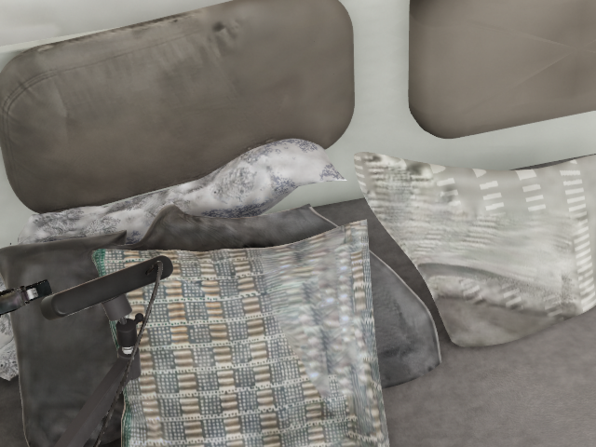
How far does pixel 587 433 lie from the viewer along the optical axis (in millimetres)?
2593

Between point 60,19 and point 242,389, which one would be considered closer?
point 242,389

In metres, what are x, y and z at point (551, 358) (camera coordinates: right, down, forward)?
(0.468, 0.248, 2.746)

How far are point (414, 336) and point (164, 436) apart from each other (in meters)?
0.542

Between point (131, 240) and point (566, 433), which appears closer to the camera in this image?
point (566, 433)

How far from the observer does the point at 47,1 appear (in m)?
2.788

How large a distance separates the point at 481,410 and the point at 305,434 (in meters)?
0.354

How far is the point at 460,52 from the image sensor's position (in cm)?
281.4

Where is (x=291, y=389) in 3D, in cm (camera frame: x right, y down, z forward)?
(-1.0, 27.7, 247.6)

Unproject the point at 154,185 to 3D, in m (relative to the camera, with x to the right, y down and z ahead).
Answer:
(-0.275, -0.072, 2.847)

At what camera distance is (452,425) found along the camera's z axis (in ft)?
8.589

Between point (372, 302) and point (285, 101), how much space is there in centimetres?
48.1

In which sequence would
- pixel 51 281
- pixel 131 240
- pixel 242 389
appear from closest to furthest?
1. pixel 242 389
2. pixel 51 281
3. pixel 131 240

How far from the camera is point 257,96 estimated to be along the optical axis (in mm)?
2823

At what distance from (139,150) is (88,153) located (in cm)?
10.0

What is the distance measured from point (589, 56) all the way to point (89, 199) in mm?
1010

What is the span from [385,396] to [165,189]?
0.636m

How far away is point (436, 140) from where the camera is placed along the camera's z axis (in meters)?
3.121

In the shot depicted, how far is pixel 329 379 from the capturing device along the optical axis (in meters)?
2.503

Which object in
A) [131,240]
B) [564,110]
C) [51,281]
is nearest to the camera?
[51,281]

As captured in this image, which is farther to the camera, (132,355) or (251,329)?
(251,329)

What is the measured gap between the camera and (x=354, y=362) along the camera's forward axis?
2.532 metres

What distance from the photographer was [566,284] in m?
2.832
